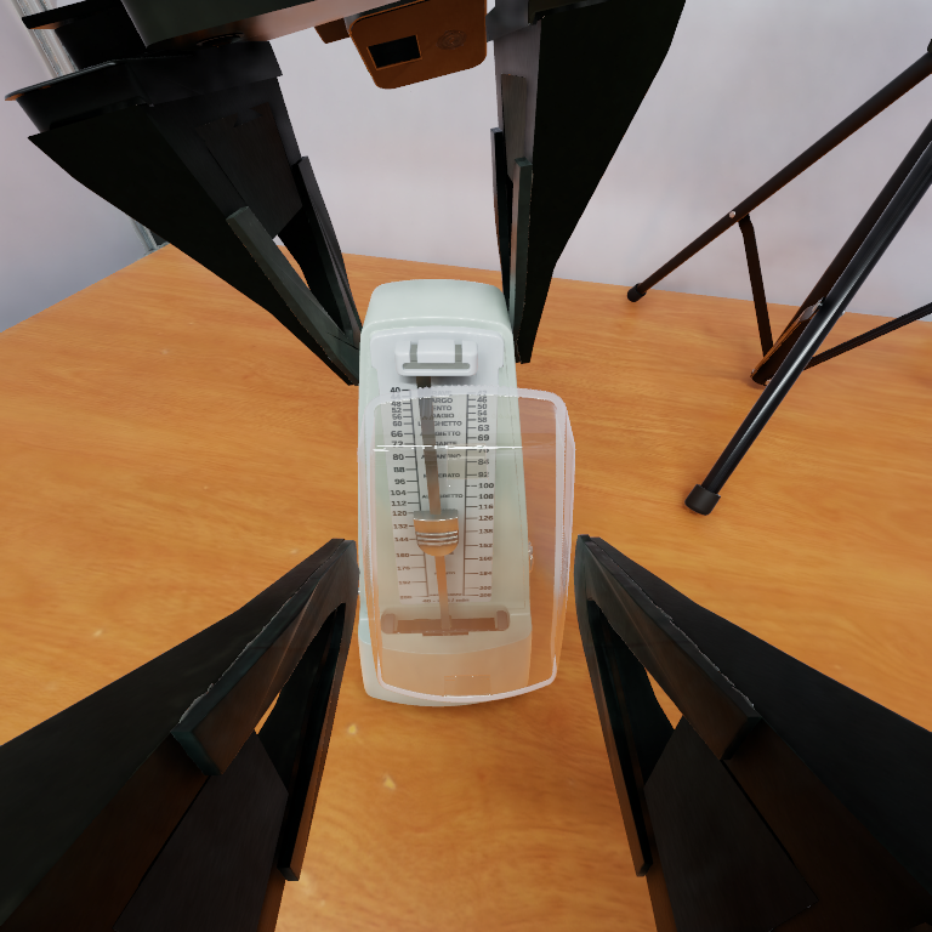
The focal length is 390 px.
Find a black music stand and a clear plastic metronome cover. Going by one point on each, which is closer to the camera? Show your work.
Black music stand: at (791, 357), depth ≈ 26.0 cm
Clear plastic metronome cover: at (453, 574), depth ≈ 8.4 cm
Compare the depths: 8.4 < 26.0
Closer: clear plastic metronome cover
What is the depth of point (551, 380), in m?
0.408
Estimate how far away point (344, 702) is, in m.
0.212
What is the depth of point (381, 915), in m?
0.162
